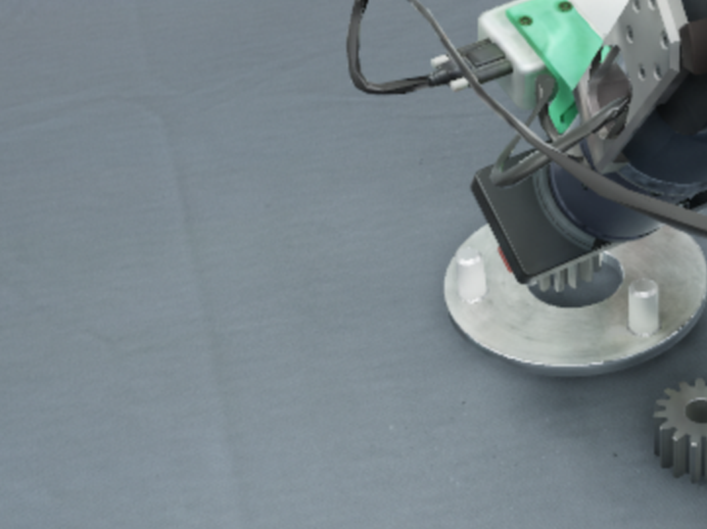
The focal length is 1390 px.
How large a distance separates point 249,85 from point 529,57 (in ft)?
1.273

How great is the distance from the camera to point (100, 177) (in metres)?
0.883

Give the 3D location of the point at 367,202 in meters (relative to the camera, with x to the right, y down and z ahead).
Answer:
(0.008, -0.036, 0.818)

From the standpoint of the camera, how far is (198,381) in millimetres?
717

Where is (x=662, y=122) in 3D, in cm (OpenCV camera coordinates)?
(10.5, -4.8, 47.2)

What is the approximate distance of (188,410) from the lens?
70.1cm

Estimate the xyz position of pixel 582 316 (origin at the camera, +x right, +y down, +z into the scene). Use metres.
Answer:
(0.116, 0.026, 0.699)

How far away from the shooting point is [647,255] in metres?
0.729

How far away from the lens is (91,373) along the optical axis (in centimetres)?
73.6

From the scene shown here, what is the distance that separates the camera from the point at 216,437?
26.86 inches

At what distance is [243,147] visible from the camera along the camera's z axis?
2.902ft

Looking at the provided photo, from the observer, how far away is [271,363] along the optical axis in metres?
0.720

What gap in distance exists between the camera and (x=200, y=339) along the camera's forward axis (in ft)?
2.438
